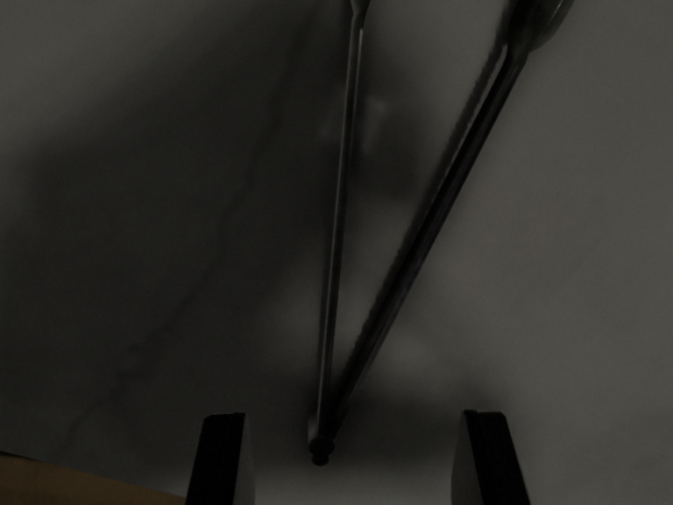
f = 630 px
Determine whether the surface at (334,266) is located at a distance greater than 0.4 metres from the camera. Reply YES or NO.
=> NO
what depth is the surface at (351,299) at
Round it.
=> 0.27 metres
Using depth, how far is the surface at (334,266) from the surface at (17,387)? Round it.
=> 0.15 metres
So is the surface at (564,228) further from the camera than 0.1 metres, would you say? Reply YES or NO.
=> YES
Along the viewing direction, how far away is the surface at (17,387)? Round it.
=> 0.27 metres
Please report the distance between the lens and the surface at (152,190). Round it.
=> 0.25 metres
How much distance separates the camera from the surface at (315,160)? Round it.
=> 0.25 metres
